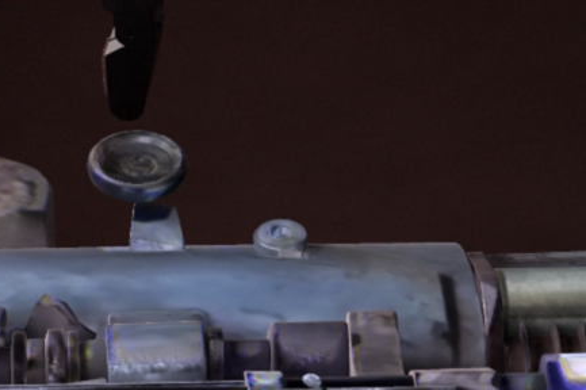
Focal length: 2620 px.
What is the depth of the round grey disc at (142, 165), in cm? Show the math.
Real size ≈ 5.0 cm
Edge pixels: (89, 174), (186, 158)
Size in the image = √((186 − 89)² + (174 − 158)²) = 98 px
Distance = focal length × real size ÷ size in the image = 2620 × 5.0 ÷ 98 = 133.7 cm
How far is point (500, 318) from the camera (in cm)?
124.1
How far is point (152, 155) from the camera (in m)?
1.321
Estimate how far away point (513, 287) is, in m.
1.250
